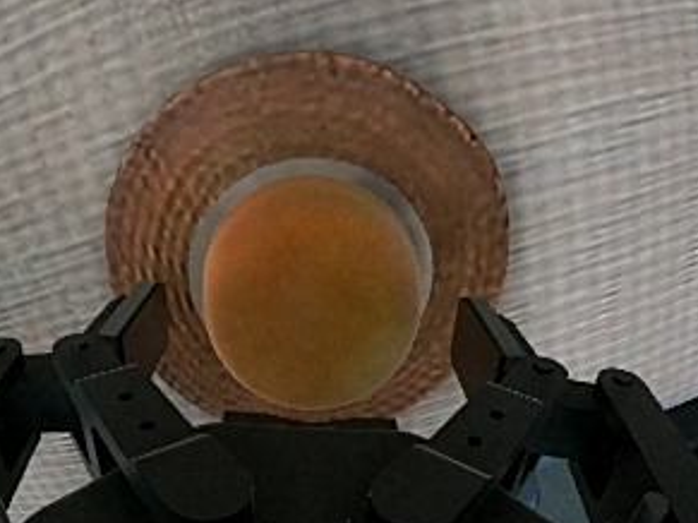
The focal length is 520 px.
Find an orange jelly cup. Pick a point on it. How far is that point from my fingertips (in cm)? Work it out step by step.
Where the fingertips would meet: pixel (311, 311), depth ≈ 15.4 cm
Orange jelly cup: pixel (320, 327), depth ≈ 14.3 cm
Forward = object depth − fingertip depth = 14.3 − 15.4 = -1.1 cm
Right of the fingertips ≈ 0.2 cm
Down from the fingertips ≈ 0.3 cm
Distance = √(forward² + right² + down²) = √((-1.1)² + 0.2² + 0.3²) = 1.2 cm
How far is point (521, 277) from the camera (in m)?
0.200
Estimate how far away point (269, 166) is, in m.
0.177
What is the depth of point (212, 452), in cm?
6.6
